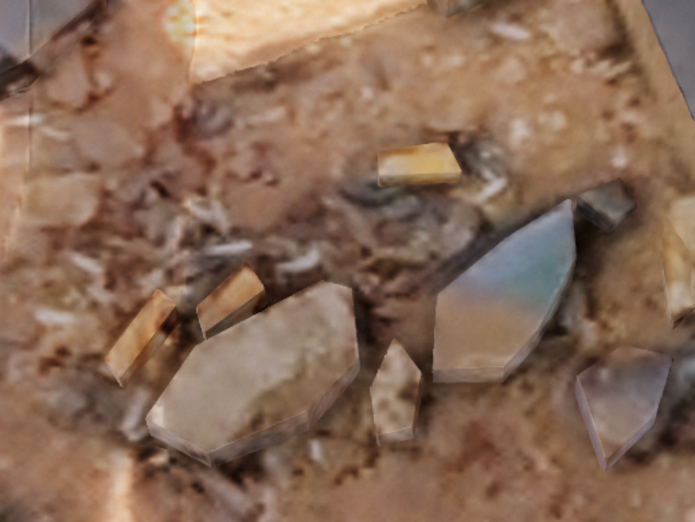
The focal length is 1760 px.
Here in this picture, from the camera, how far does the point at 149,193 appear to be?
49.3 centimetres

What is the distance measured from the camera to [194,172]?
1.628 feet

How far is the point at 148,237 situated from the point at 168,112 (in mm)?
40

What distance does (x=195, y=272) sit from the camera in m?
0.482

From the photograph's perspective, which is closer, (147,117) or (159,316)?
(159,316)

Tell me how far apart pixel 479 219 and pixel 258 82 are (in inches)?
2.99

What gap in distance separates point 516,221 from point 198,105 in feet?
0.318

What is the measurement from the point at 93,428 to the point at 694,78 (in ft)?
0.608

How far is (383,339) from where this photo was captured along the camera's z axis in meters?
0.468

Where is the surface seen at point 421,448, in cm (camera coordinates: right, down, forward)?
(1.9, 4.8, 45.1)

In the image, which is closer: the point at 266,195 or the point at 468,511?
the point at 468,511

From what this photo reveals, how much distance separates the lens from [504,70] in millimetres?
503

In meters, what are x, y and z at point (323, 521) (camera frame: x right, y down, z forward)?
(-0.006, 0.065, 0.441)

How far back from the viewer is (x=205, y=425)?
0.445 meters

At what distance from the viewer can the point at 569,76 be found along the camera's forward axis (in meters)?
0.497

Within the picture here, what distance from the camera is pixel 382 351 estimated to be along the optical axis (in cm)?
46.6

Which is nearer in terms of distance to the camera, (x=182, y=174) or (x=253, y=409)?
(x=253, y=409)
